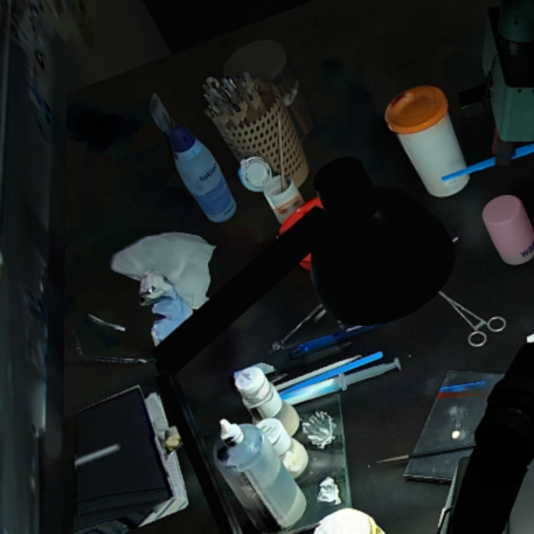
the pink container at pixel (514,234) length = 0.08 m
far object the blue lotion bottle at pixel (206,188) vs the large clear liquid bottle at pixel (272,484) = the blue lotion bottle
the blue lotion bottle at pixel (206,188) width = 0.05 m
